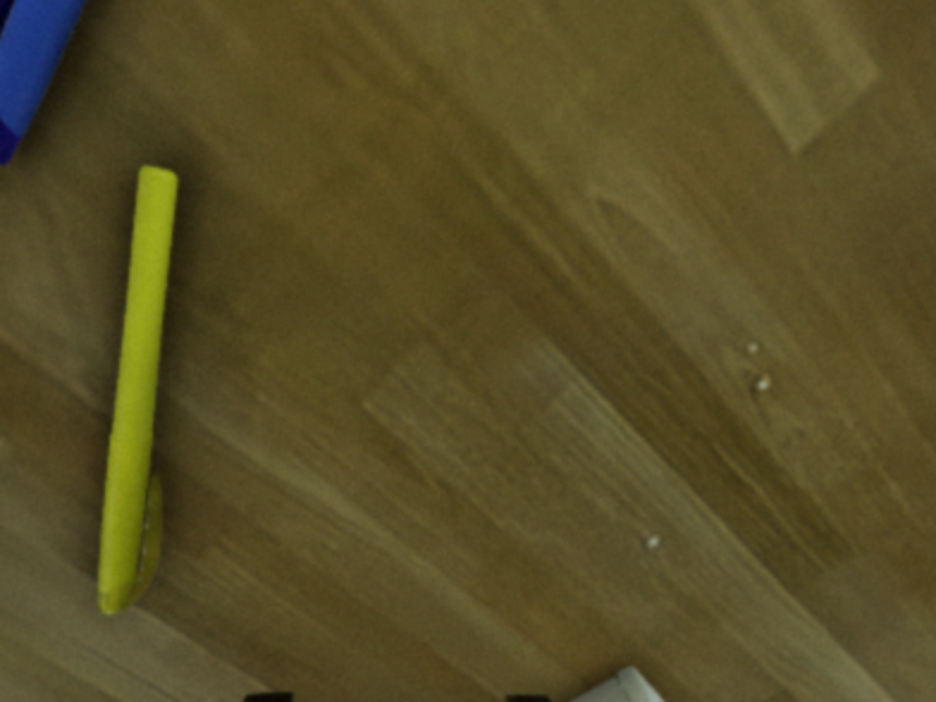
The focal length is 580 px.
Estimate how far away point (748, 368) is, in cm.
18.1
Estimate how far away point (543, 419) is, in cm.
18.3
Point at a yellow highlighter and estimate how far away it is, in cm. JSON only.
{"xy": [139, 304], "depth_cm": 15.2}
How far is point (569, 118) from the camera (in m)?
0.15
